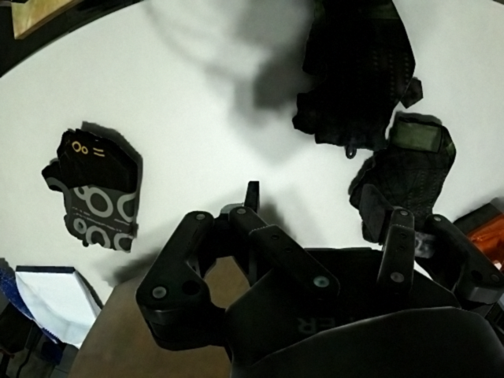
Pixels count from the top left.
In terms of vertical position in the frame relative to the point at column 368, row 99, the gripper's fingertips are further down.
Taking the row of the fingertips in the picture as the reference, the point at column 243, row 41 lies above it.
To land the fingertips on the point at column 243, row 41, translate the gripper 2.1 inches left, 4.3 inches up and 4.3 inches forward.
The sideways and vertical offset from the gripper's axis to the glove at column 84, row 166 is 9.4 inches left and 0.5 inches down.
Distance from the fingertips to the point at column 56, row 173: 12.1 inches.
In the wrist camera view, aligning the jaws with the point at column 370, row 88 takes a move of 2.7 inches right and 2.7 inches up.
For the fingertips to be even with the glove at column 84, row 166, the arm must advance 3.1 inches.
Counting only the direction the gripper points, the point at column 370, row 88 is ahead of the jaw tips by 3.4 inches.
